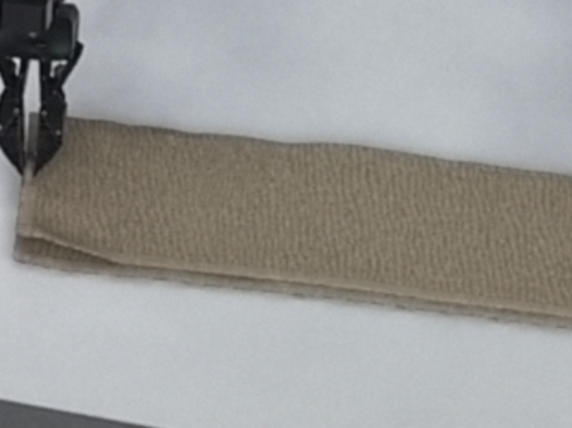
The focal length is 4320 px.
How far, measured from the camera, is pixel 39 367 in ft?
14.047

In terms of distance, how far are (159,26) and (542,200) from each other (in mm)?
440

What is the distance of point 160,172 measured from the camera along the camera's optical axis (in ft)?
14.376

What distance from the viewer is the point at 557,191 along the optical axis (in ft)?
14.400

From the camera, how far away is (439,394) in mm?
4291

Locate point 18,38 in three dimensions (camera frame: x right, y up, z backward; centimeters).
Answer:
(-26.4, 17.4, -427.8)

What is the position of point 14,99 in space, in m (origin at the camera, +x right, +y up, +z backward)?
(-0.271, 0.115, -4.312)

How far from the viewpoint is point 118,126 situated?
439.6cm

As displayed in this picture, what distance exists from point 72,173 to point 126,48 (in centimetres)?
16.5

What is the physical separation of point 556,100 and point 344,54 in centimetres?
22.4

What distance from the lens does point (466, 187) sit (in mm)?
4389

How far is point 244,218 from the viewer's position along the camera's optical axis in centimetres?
436.1

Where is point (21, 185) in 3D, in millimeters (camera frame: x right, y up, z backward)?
(-266, 28, -4348)

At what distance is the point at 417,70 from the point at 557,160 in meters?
0.175

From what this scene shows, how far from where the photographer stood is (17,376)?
427.6 centimetres

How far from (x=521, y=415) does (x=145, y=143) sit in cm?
47.5

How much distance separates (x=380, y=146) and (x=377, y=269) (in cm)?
14.5

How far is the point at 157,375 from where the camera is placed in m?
4.285
